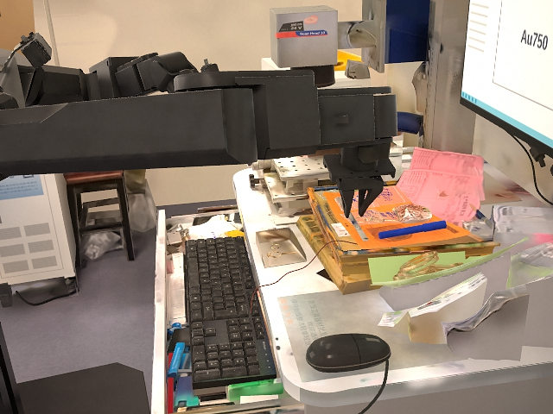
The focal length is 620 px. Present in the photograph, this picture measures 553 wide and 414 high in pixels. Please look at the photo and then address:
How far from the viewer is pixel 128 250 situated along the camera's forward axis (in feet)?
8.435

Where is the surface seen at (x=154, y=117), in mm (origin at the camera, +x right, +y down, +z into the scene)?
(-138, -101, 697)

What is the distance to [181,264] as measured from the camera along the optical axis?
3.946 ft

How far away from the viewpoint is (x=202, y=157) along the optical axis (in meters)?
0.697

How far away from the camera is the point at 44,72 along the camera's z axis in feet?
4.103

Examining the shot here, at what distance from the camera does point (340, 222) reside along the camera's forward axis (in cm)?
103.6

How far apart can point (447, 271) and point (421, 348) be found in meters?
0.114

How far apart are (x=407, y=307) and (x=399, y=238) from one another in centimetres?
13.2

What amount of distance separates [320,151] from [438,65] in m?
0.285

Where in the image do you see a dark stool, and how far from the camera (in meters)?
(73, 201), 2.471 meters

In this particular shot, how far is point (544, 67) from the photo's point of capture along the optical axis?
0.862 metres

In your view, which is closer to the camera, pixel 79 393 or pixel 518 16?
pixel 518 16

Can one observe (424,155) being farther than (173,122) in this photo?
Yes

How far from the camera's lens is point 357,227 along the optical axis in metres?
1.012

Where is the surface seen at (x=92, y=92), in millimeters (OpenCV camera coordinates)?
(-439, -273, 1472)

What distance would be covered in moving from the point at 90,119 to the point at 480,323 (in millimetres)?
535

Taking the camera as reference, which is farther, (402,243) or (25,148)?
(402,243)

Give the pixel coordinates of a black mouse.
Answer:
(342, 350)

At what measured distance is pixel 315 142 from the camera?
75.9cm

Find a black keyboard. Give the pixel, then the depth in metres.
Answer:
(222, 340), 0.944 metres
